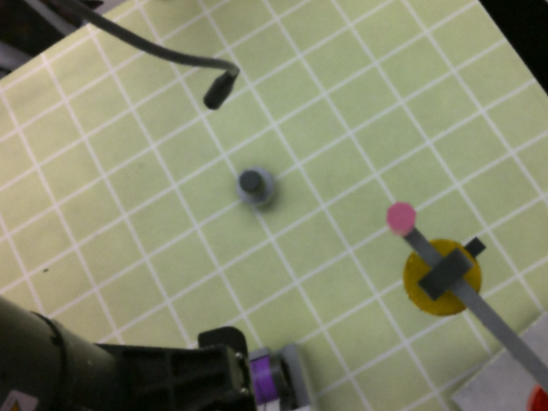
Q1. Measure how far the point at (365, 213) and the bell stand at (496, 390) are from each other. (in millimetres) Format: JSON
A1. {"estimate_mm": 155}

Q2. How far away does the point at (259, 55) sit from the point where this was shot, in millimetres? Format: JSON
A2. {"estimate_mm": 507}

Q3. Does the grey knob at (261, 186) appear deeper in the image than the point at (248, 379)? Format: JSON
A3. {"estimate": true}

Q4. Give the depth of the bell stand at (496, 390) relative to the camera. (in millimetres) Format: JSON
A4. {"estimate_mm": 413}

